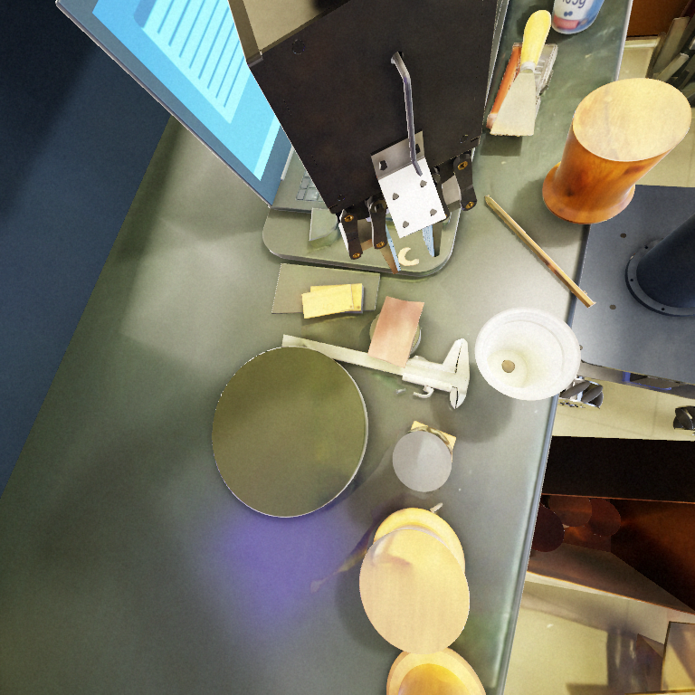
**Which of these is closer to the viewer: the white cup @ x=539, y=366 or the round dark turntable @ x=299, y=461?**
white cup

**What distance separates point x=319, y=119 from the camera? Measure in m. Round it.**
0.14

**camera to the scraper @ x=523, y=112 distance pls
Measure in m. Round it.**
0.40

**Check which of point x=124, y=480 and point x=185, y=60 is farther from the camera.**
point x=124, y=480

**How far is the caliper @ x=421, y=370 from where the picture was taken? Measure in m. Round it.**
0.38

